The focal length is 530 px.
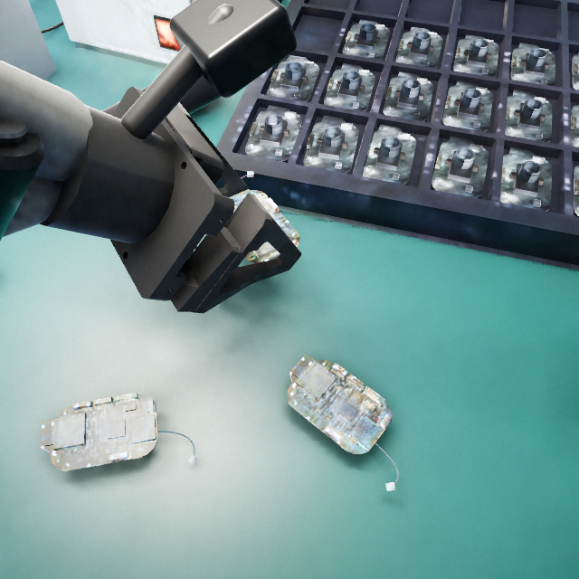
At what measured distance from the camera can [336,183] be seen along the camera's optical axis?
40.1 centimetres

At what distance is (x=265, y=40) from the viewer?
0.736ft

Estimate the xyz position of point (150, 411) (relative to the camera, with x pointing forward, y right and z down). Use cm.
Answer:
(31.5, -8.2, 7.2)

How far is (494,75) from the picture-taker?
1.576 feet

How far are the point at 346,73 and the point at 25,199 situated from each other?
1.080 feet

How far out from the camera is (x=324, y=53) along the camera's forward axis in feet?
1.62

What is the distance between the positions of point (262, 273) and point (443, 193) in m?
0.17

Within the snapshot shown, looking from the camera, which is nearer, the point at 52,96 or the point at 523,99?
the point at 52,96

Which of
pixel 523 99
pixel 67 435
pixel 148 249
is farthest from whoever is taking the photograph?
pixel 523 99

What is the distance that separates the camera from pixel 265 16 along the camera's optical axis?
0.22 metres

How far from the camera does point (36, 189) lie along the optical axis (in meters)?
0.22

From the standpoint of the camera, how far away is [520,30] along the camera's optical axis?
0.53 metres

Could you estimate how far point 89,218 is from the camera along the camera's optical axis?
23.3 cm

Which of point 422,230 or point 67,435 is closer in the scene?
point 67,435

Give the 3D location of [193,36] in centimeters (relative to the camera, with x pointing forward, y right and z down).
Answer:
(22.7, -4.1, -10.8)

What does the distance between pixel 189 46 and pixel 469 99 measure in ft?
0.96

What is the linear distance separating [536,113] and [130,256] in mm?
352

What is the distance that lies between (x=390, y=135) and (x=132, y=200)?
265 mm

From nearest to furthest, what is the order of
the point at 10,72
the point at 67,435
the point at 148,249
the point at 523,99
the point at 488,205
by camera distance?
the point at 10,72 → the point at 148,249 → the point at 67,435 → the point at 488,205 → the point at 523,99

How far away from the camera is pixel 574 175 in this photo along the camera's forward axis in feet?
1.35

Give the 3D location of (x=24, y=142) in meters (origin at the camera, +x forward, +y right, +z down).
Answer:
(0.180, -0.089, -0.050)

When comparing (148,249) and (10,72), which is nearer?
(10,72)
